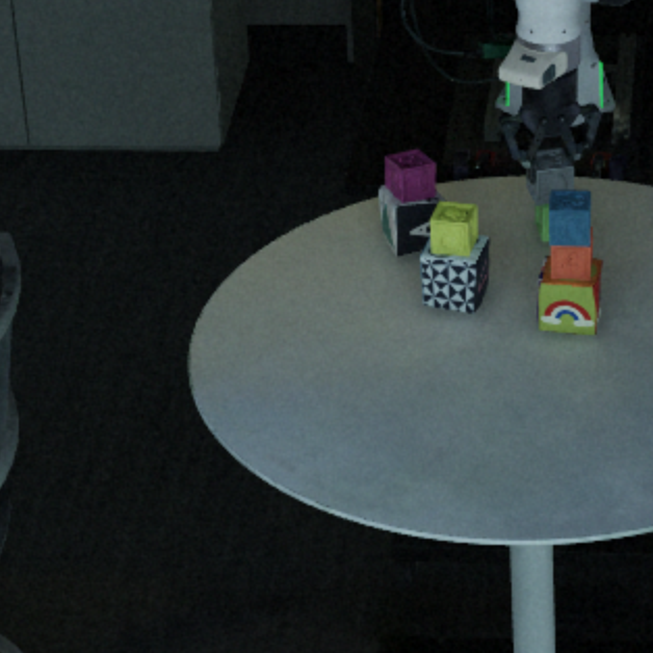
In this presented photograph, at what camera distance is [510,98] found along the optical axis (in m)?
4.50

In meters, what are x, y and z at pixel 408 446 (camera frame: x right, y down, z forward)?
(0.105, 0.153, 3.684)

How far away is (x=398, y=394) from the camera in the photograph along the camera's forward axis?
3.79m

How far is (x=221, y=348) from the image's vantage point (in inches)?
153.85

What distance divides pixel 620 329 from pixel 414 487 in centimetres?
45.4

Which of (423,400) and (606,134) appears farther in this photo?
(606,134)

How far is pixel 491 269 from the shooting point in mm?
4047

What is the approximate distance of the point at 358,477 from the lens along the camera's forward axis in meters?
3.63

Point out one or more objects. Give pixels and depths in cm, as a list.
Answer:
- pink block [408,167]: 404.6 cm
- yellow block [446,240]: 391.5 cm
- blue block [572,211]: 380.0 cm

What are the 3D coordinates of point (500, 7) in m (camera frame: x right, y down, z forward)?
(0.298, -0.547, 4.916)

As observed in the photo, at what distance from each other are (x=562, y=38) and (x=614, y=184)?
47.1 cm

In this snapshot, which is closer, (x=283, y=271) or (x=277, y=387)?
(x=277, y=387)

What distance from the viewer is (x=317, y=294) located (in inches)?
158.07

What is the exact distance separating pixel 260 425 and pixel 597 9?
1.44 metres

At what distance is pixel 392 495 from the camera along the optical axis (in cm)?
359.2

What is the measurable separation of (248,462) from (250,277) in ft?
1.51

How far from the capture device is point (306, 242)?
4.14 metres
